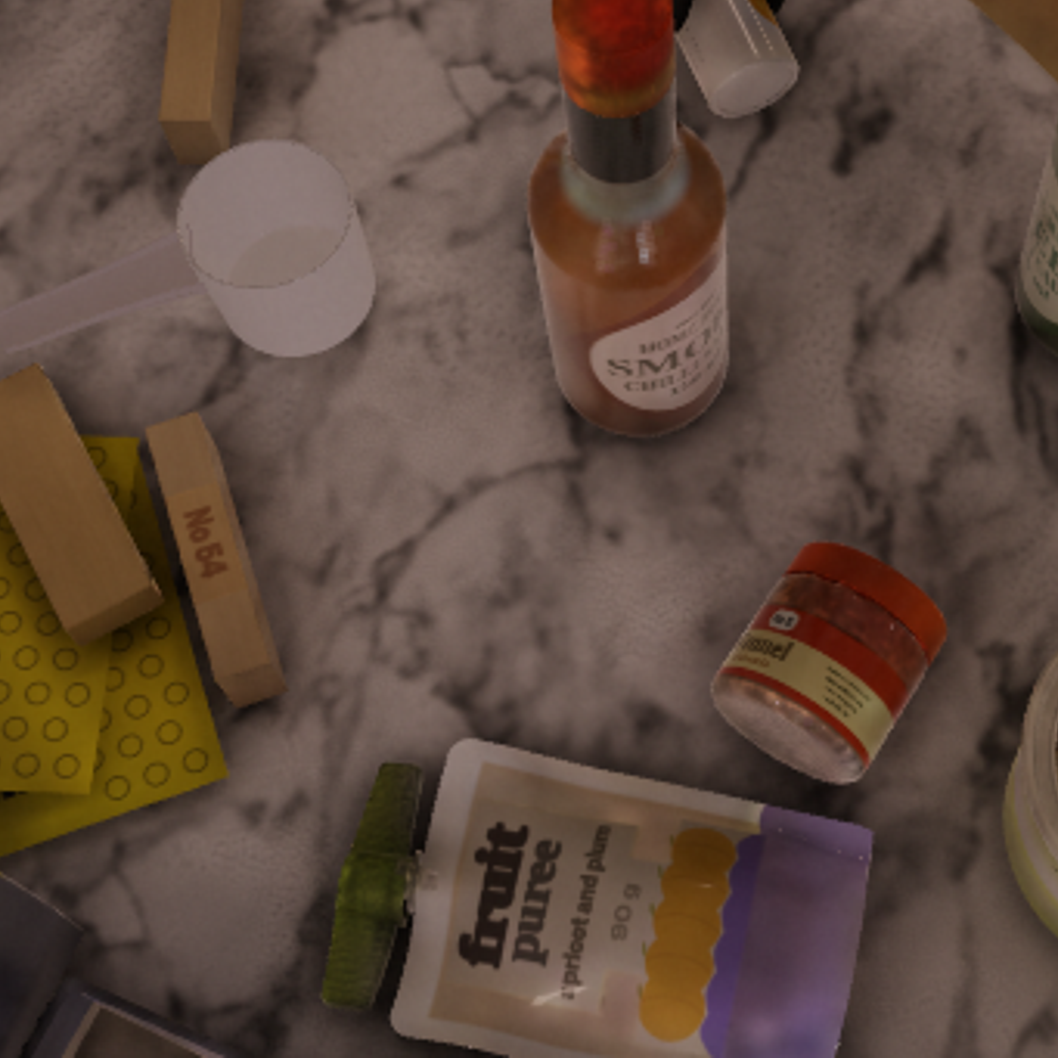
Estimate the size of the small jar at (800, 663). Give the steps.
Physical size ≈ 4.4 cm
Edge pixels: (747, 628), (892, 725)
Size in pixels = √((892 − 747)² + (725 − 628)²) = 174 px
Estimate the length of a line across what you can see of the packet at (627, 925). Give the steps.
Physical size ≈ 11.4 cm
Edge pixels: (406, 880), (852, 972)
Size in pixels = √((852 − 406)² + (972 − 880)²) = 455 px
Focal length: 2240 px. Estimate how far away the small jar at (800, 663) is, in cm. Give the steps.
Depth = focal length × physical size / size in pixels = 2240 × 4.4 / 174 = 56.6 cm
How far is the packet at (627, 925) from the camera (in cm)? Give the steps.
Depth = focal length × physical size / size in pixels = 2240 × 11.4 / 455 = 56.1 cm
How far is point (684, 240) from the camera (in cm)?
53.3
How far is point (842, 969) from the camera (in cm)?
53.6
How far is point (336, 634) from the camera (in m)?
0.603
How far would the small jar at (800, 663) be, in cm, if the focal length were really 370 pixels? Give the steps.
Depth = focal length × physical size / size in pixels = 370 × 4.4 / 174 = 9.4 cm
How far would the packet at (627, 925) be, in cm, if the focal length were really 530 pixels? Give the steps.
Depth = focal length × physical size / size in pixels = 530 × 11.4 / 455 = 13.3 cm
